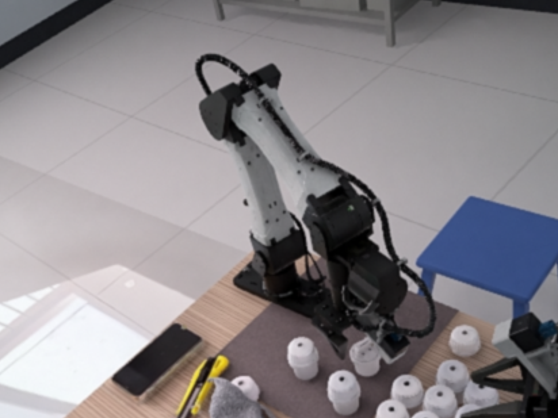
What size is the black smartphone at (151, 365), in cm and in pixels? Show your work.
Real span ≈ 16.1 cm
Edge pixels: (124, 390), (190, 330)
Span in pixels = √((190 - 124)² + (390 - 330)²) = 89 px
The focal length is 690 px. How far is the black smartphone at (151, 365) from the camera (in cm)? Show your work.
Distance from the camera = focal length · real span / span in pixels = 690 · 16.1 / 89 = 124.8 cm
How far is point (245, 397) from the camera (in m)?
1.08
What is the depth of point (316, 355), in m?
1.11
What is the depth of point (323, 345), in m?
1.18
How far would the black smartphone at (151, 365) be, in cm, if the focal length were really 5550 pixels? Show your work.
Distance from the camera = focal length · real span / span in pixels = 5550 · 16.1 / 89 = 1004.0 cm
